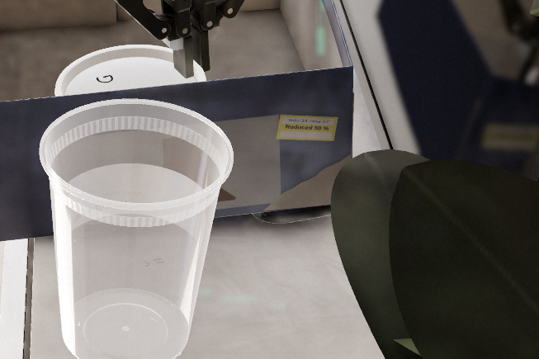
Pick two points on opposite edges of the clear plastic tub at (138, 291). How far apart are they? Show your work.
True size ~ 9.5 cm
Edge pixels: (53, 229), (211, 229)
Size in pixels = 211 - 53 = 158 px
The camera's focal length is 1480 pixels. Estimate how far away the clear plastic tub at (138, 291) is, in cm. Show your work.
Depth = focal length * true size / size in pixels = 1480 * 9.5 / 158 = 89.0 cm
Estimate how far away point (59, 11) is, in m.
1.287
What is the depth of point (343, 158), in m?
1.059
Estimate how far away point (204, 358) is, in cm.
96.0
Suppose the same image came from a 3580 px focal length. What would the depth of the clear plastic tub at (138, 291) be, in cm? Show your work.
Depth = focal length * true size / size in pixels = 3580 * 9.5 / 158 = 215.3 cm
